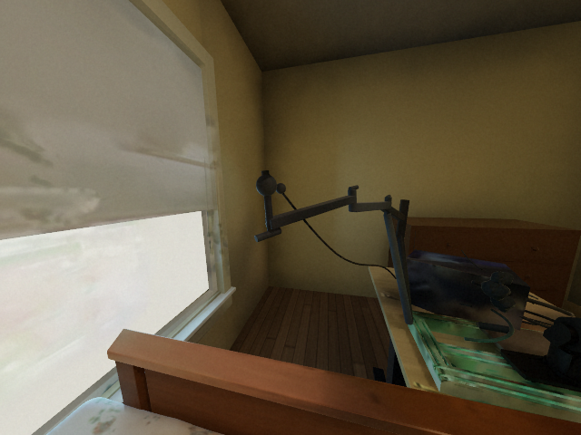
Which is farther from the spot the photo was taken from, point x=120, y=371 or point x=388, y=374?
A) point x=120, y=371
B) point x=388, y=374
B
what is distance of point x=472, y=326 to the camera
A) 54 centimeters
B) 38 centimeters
A
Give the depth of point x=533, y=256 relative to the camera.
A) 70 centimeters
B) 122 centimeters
B
